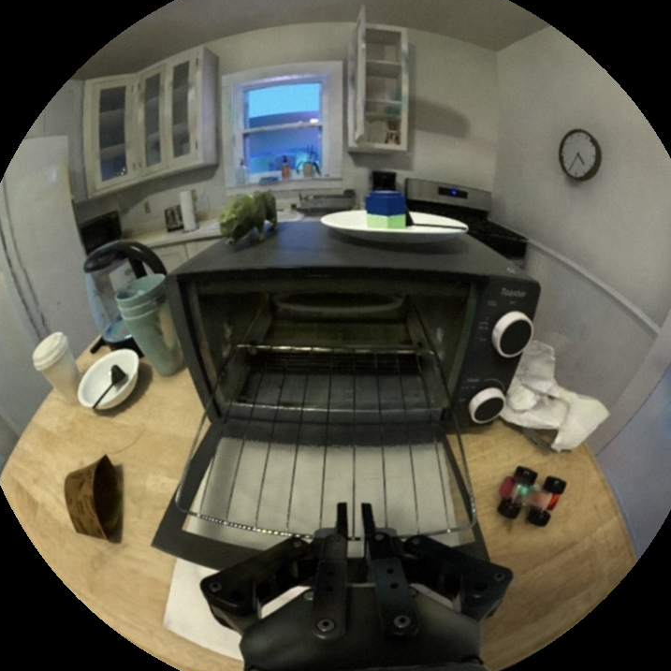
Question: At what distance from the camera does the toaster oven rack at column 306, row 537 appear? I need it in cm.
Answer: 14.4

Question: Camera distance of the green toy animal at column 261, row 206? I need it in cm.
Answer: 26.1

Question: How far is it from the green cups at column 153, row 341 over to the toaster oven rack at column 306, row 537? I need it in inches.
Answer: 13.4

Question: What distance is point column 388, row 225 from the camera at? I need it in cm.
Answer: 24.8

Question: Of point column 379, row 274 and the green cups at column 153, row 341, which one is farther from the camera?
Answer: green cups at column 153, row 341

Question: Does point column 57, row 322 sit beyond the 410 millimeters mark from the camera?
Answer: Yes.

